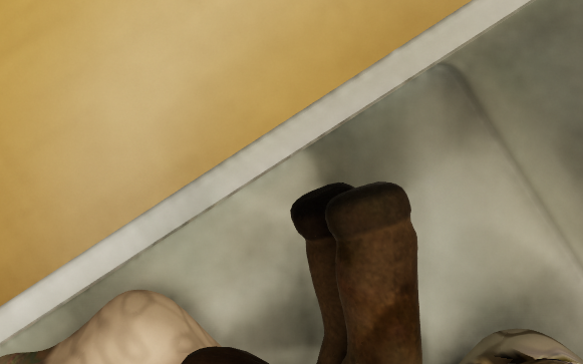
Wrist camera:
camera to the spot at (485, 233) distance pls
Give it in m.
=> Roughly 0.288 m from the viewpoint.
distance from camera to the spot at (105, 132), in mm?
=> I'd say 281 mm.
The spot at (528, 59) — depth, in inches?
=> Around 8.5 in.
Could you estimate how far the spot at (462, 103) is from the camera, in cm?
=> Maybe 28.3 cm.
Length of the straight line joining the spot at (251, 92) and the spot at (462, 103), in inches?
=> 3.8 in
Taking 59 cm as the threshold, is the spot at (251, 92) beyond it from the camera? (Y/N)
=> N
